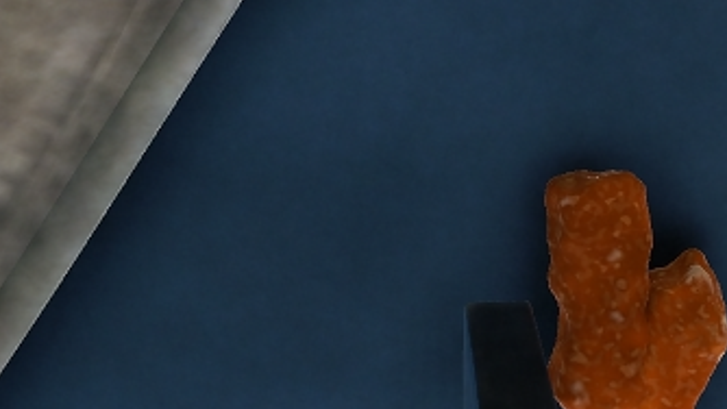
(1) how far is it the surface at <183, 268> to the surface at <464, 53>
A rough figure will do.
Solution: 4 cm
(2) how far is it the surface at <190, 98> to the surface at <238, 42>
A rough figure will do.
Solution: 1 cm
(3) how far is it the surface at <440, 325> to the surface at <229, 79>
A rough figure will do.
Solution: 4 cm
(4) What depth would a depth sensor at the camera report for the surface at <190, 98>? A rough figure will do.
Solution: 18 cm
(5) The surface at <701, 399> closer than 50 cm to the lens? (yes/no)
Solution: Yes
(6) Depth reading at the surface at <229, 79>? A rough figure will do.
Solution: 18 cm
